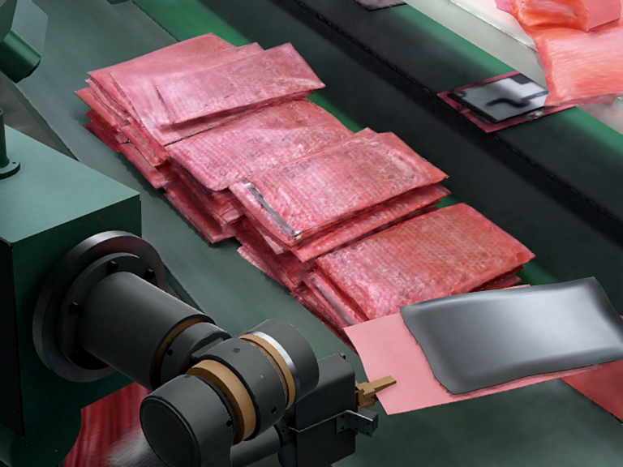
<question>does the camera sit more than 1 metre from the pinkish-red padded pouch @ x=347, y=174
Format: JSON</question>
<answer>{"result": true}</answer>
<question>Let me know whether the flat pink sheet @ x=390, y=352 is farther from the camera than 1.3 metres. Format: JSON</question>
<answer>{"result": true}</answer>
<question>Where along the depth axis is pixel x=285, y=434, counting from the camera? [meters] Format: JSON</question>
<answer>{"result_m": 1.53}</answer>
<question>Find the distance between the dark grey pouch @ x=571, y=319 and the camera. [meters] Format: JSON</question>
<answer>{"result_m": 1.72}</answer>
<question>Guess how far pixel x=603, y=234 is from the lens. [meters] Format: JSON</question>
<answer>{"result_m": 2.17}</answer>
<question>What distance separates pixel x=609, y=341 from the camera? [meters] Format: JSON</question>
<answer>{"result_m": 1.67}</answer>
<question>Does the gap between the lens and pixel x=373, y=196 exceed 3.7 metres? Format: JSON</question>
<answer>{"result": false}</answer>
